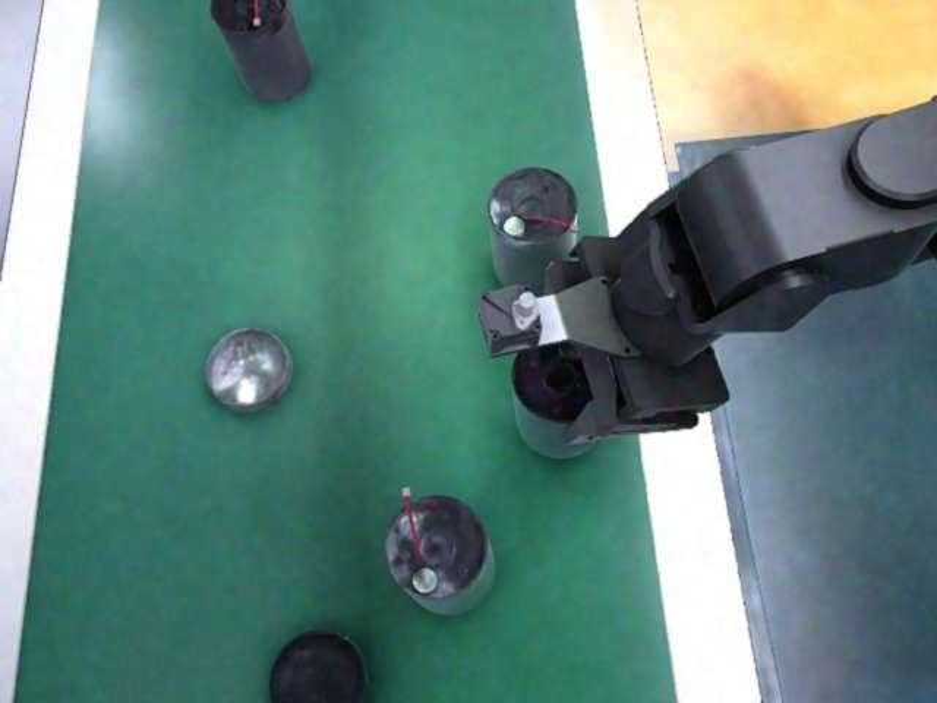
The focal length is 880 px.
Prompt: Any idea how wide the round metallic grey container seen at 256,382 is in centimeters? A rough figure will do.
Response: approximately 6 cm

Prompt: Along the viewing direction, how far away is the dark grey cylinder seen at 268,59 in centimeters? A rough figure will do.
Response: approximately 68 cm

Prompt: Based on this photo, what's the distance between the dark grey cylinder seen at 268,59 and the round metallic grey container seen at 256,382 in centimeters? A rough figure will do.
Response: approximately 25 cm

